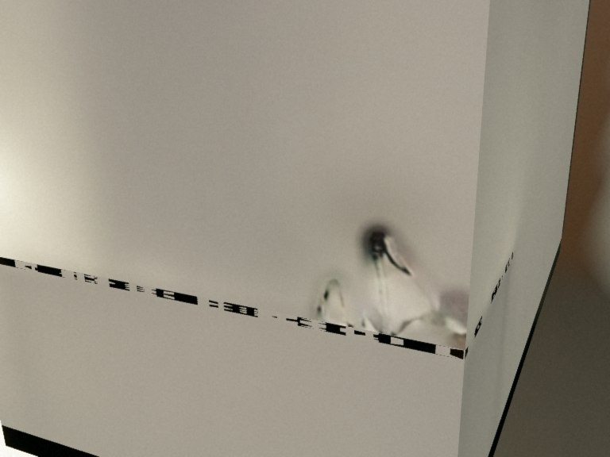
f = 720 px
[request] distance from camera to the surface at x=507, y=397?
[reply] approx. 2.92 metres
[request] I want to know how far the surface at x=56, y=452 is from the camera.
[reply] approx. 2.72 metres
[request] How far from the camera would you say the surface at x=434, y=344 is?
[reply] approx. 1.88 metres
[request] Which of the two, the surface at x=522, y=362 or the surface at x=395, y=337, is further from the camera?
[reply] the surface at x=522, y=362
